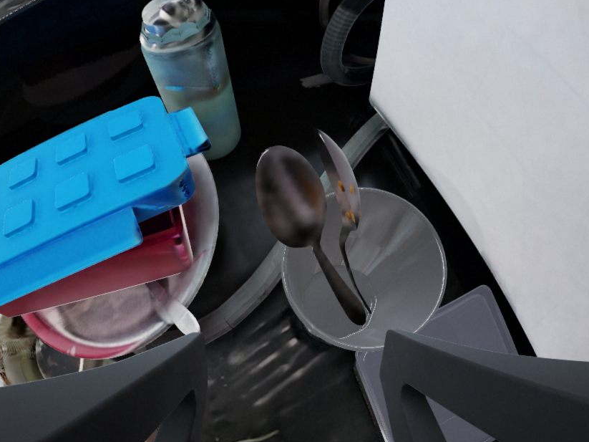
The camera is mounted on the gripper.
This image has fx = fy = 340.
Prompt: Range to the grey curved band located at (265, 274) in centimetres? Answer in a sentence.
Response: The photo places the grey curved band located at (265, 274) at a depth of 27.7 cm.

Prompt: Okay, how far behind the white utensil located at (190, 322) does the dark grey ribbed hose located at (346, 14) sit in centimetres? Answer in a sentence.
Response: The additional distance from the camera to the dark grey ribbed hose located at (346, 14), beyond the white utensil located at (190, 322), is 5.0 cm.

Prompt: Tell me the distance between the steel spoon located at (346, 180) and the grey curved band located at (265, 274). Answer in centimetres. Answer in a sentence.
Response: The actual distance between the steel spoon located at (346, 180) and the grey curved band located at (265, 274) is close to 15.2 cm.

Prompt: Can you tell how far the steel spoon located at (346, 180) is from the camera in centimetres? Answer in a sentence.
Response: In this image, the depth of the steel spoon located at (346, 180) is roughly 14.5 cm.

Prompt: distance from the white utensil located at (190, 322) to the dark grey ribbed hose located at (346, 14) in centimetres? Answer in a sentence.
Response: The distance from the white utensil located at (190, 322) to the dark grey ribbed hose located at (346, 14) is 28.0 cm.

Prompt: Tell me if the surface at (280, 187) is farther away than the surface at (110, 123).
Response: no

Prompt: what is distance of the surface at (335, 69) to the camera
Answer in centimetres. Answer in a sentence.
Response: In this image, the depth of the surface at (335, 69) is roughly 30.7 cm.

